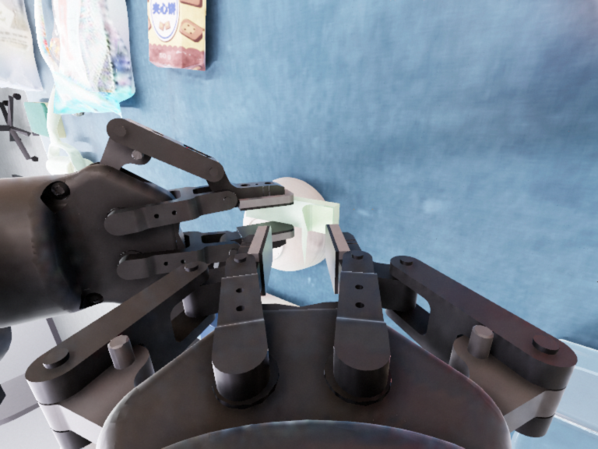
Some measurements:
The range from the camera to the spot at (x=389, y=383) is 2.4 inches.
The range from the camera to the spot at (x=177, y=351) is 3.9 inches.
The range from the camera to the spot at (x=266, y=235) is 5.6 inches.
